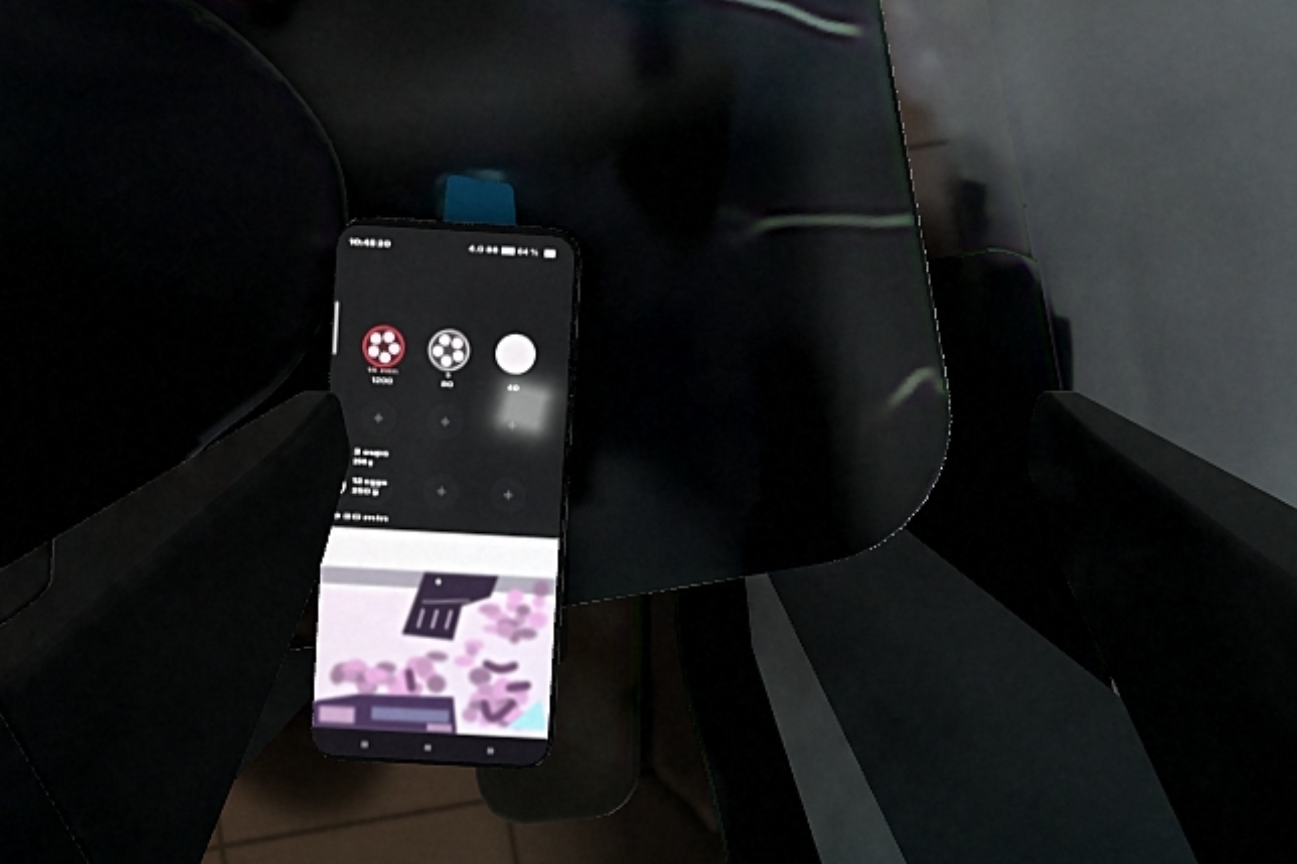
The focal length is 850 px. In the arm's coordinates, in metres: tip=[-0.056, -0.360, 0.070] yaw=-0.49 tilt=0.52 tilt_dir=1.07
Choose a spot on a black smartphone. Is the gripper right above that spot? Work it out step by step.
Black smartphone: at (399, 611)
Where the gripper would land: (665, 368)
Offset right in the picture ≈ -0.080 m
Offset up in the picture ≈ -0.072 m
Picture right, in the arm's axes = (cos(yaw), sin(yaw)) = (cos(-0.49), sin(-0.49)) = (0.882, -0.471)
Picture up, in the arm's axes = (-sin(yaw), cos(yaw)) = (0.471, 0.882)
Move = offset right × picture right + offset up × picture up = -0.080 × (0.882, -0.471) + (-0.072) × (0.471, 0.882) = (-0.104, -0.026) m
New position = tip + move = (-0.056, -0.360) + (-0.104, -0.026) = (-0.160, -0.386) m
Length of the move = √((-0.104)² + (-0.026)²) = 0.107 m
Lined up (within 0.02 m)? 0.107 ≥ 0.02, so no
